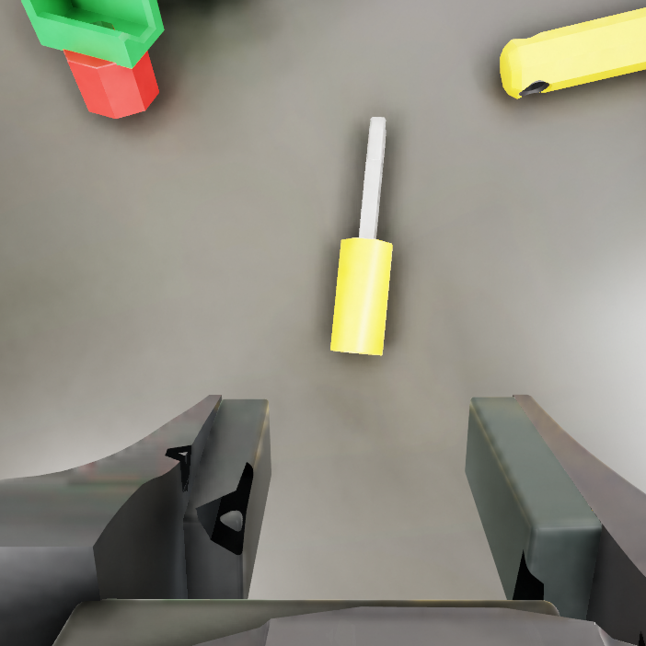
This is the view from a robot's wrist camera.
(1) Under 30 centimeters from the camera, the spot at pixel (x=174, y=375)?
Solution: yes
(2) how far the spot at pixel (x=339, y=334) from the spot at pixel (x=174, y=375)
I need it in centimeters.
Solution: 6.5 centimeters or so.
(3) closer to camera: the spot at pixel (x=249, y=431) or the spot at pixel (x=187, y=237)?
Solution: The nearer one is the spot at pixel (x=249, y=431).
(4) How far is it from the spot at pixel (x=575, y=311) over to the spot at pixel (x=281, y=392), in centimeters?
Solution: That's roughly 10.6 centimeters.
